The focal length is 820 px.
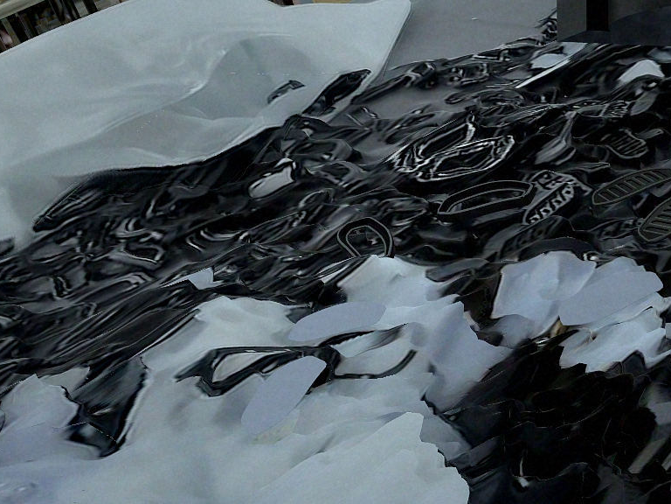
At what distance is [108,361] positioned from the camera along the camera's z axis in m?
0.51

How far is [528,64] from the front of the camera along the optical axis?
78.9cm

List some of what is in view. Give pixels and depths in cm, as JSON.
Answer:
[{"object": "flat pale blue-grey sheet", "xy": [594, 300], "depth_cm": 41.4}]

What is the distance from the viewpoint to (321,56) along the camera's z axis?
936 millimetres

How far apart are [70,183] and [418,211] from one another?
383 mm

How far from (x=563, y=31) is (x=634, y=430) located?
1.056 ft

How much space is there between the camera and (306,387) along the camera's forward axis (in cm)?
40.0

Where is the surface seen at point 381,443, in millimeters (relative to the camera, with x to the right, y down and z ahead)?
(18, 75, 324)

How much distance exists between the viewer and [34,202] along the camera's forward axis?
80.0 centimetres

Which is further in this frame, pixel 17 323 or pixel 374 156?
pixel 374 156

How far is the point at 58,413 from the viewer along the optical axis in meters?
0.46

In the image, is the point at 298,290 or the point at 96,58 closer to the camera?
the point at 298,290

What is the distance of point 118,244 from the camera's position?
2.405 ft

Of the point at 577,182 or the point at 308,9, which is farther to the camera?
the point at 308,9

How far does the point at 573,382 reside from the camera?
0.37 meters

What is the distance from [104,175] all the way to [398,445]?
523 millimetres

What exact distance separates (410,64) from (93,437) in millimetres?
594

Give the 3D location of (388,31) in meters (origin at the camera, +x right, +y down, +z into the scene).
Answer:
(0.067, -0.279, 1.047)
